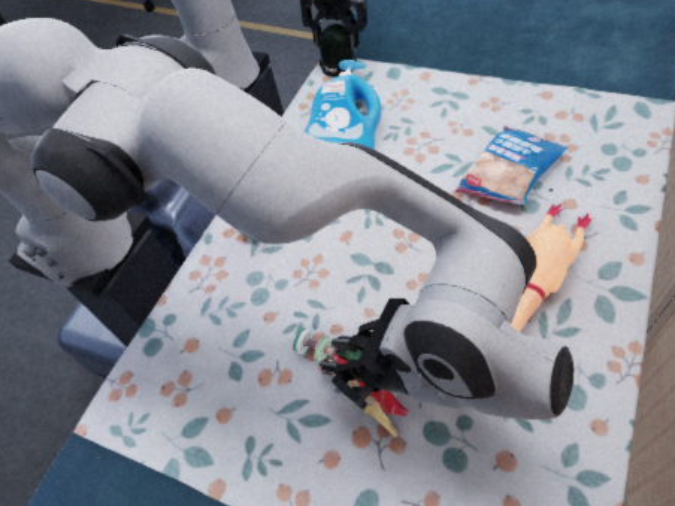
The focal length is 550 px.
Is the spot at pixel (623, 148) or is the spot at pixel (405, 96) the farther one from the camera? -> spot at pixel (405, 96)
Is the blue snack bag at (489, 178) or is the spot at pixel (442, 447) the farther one from the camera? -> blue snack bag at (489, 178)
Give me the range from the camera to the spot at pixel (509, 132). (Unit: centimetres) Digits only. -> 101.9
Let me know the depth of the spot at pixel (666, 464). (Unit: centimetres) Digits only. -> 106.4
Depth estimate for the spot at pixel (571, 82), please. (Unit: centimetres) Digits only. -> 108.7
